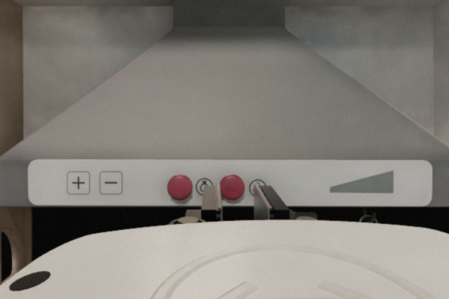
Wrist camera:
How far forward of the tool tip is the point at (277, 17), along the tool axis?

6.0 centimeters.

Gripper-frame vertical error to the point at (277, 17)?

10.8 centimeters up.

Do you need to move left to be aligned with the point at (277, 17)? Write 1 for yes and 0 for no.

0

